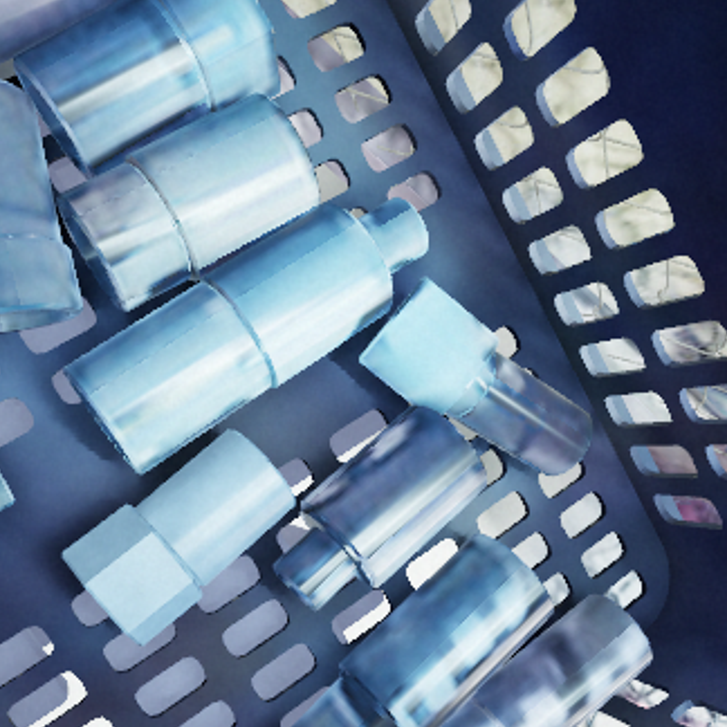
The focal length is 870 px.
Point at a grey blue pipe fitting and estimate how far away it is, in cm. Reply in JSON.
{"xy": [218, 523], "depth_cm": 22.4}
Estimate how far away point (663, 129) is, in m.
0.205
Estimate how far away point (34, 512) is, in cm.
23.4
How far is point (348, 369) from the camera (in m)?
0.264
